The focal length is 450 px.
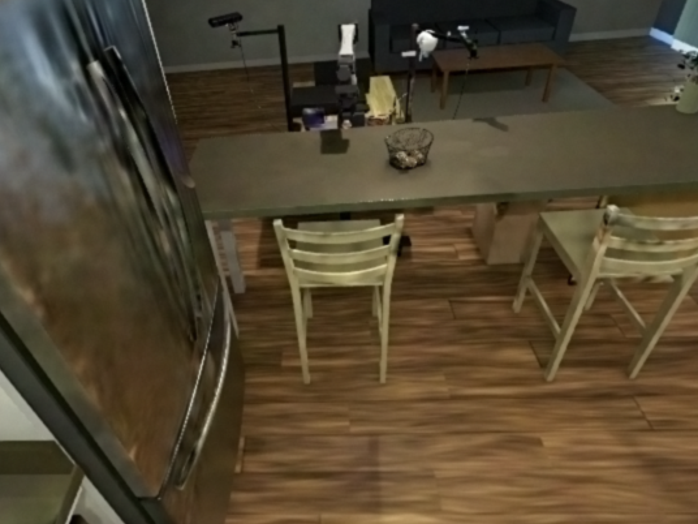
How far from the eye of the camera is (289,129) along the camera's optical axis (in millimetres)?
2525

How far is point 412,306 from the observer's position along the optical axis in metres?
2.519

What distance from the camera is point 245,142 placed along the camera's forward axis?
2.065 m

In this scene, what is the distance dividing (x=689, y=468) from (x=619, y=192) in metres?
1.082

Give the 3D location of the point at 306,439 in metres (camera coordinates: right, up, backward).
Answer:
(-0.193, -0.746, -1.958)

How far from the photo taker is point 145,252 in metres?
1.011

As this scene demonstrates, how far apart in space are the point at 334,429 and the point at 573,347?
4.017ft

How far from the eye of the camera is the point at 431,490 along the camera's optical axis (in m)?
1.826

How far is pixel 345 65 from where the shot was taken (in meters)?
1.825

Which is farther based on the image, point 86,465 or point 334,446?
point 334,446

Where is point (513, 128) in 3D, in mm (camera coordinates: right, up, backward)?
(733, 615, -2086)

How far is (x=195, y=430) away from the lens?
1352mm

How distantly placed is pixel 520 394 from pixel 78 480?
5.873ft

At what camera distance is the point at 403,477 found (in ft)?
6.093

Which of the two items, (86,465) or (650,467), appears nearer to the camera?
(86,465)

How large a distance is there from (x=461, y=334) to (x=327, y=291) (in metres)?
0.752

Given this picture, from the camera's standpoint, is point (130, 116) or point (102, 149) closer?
point (102, 149)
